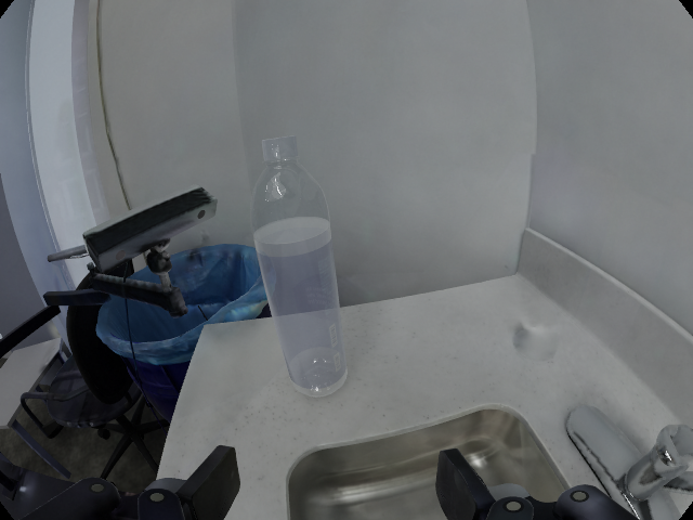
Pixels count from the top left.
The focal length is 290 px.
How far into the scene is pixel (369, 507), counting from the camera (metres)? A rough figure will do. 0.30
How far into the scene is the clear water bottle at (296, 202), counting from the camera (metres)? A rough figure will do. 0.22
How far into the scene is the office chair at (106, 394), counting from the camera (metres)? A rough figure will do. 0.57
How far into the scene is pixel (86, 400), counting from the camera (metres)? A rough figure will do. 0.67
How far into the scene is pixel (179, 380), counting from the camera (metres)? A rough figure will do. 0.54
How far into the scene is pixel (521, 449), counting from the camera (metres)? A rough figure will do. 0.26
